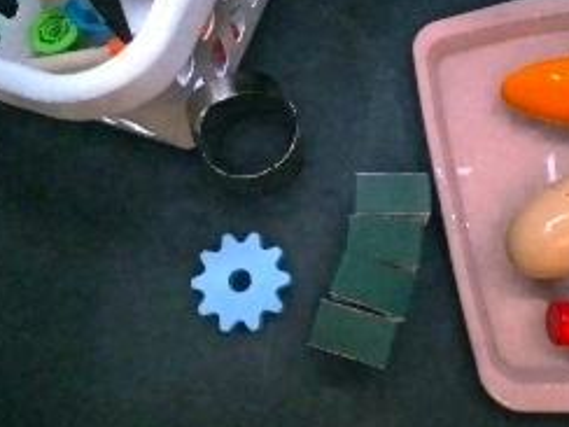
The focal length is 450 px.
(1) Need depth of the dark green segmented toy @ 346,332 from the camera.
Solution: ~20.0 cm.
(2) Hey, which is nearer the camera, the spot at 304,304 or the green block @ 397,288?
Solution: The green block @ 397,288.
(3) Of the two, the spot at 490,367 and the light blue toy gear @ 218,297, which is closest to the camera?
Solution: The spot at 490,367.
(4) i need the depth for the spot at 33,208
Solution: ~29.3 cm.
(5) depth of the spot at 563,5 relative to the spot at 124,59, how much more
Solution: ~8.1 cm.
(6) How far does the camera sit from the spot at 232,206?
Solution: ~26.8 cm.
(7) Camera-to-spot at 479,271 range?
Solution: ~22.8 cm.
